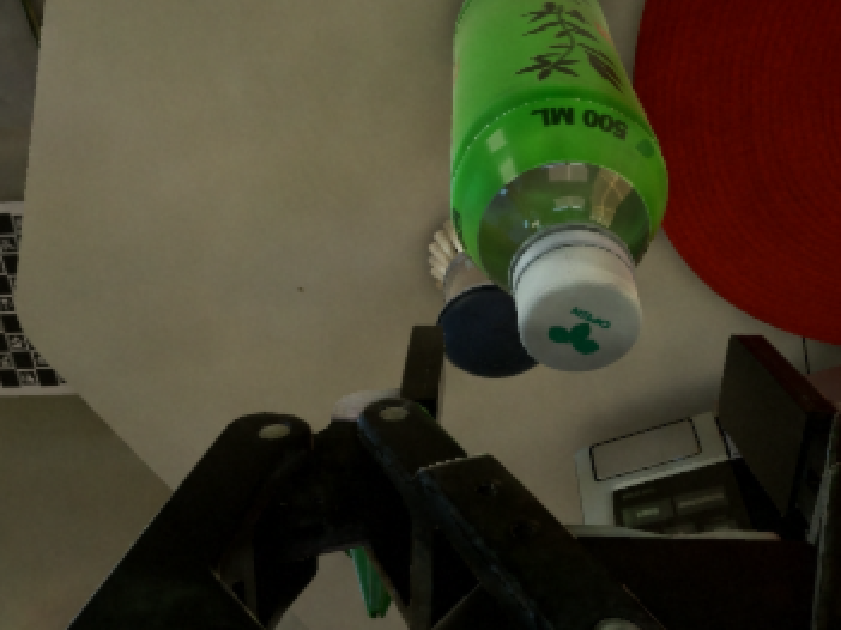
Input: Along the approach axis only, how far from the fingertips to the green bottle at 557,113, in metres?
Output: I'd say 0.049 m.
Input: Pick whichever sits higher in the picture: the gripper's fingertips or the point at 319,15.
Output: In the picture, the point at 319,15 appears higher than the gripper's fingertips.
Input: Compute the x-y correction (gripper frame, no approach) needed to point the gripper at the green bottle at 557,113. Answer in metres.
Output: You'd move 0.001 m left and 0.050 m up.
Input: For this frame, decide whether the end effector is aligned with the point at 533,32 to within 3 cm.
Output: No.
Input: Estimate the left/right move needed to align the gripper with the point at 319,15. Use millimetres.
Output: From here, 90 mm left.
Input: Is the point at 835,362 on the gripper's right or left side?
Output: That's right.
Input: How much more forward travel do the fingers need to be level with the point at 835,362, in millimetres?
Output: Something like 266 mm.
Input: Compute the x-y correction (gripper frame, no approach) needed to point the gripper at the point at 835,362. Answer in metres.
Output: Go 0.207 m right and 0.127 m down.
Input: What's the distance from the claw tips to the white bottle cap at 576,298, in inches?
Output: 0.6 in.
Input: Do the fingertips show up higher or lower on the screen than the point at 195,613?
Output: In the shot, the fingertips appear higher than the point at 195,613.
